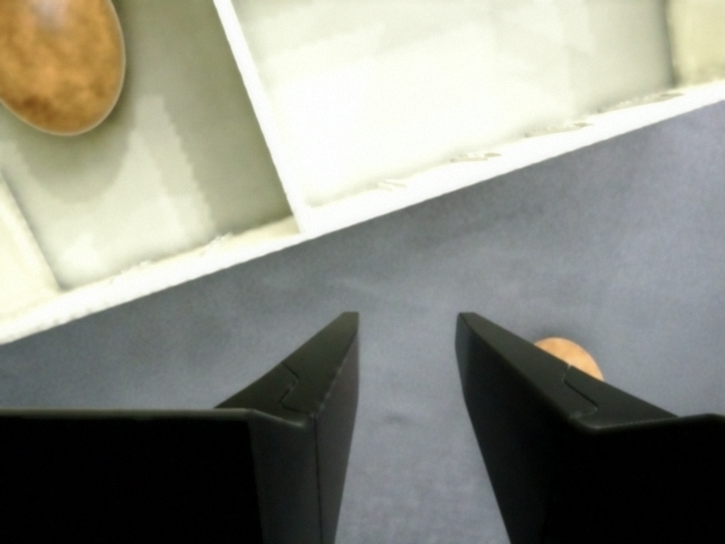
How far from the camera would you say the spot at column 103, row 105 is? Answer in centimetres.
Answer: Depth: 15.2cm.
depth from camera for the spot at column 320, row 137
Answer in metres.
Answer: Depth: 0.187m.
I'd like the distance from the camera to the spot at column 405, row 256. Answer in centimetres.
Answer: I'd say 20.5cm.
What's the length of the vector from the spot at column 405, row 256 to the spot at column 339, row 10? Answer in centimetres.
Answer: The distance is about 10.4cm.
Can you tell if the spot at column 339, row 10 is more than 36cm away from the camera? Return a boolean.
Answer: false
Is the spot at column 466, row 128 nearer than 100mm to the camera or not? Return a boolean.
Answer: false
